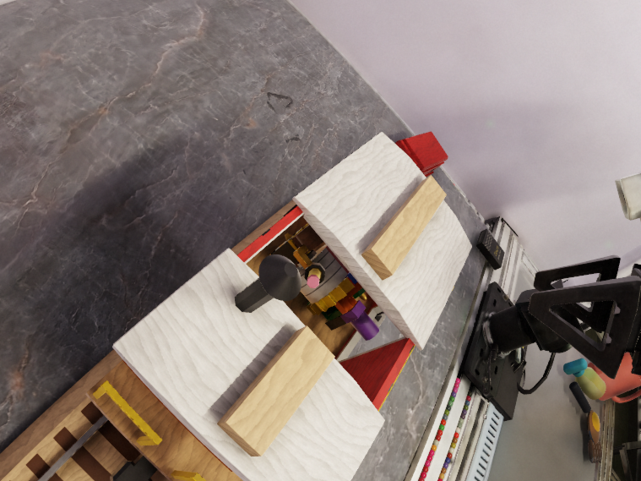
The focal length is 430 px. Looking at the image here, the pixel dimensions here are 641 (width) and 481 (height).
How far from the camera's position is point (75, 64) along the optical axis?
0.39 metres

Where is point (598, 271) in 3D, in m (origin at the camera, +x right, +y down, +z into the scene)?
(0.238, 0.026, 0.317)

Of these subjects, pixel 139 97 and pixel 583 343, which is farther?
pixel 139 97

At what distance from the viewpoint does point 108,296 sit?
323 mm

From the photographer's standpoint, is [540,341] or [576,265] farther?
[540,341]

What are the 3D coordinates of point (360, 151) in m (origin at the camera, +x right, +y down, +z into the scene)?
(0.028, -0.063, 0.301)

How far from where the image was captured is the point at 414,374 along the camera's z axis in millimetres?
490

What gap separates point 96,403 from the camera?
0.21 metres

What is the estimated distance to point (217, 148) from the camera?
46.0 cm

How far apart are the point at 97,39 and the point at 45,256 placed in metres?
0.27

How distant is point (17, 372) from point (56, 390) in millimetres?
33

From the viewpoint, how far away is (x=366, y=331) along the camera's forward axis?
1.030 ft

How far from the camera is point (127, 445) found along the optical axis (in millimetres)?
256

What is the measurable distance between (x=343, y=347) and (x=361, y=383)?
0.273 feet

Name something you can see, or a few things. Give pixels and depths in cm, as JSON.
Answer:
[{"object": "short roof", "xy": [240, 374], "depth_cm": 17.2}, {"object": "small spray bottle", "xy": [580, 370], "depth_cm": 70.9}, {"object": "cabin", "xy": [288, 219], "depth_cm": 23.7}]

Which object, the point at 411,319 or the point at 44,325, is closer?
the point at 411,319

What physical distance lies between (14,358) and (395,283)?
0.910ft

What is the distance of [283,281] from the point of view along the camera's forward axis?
6.36 inches
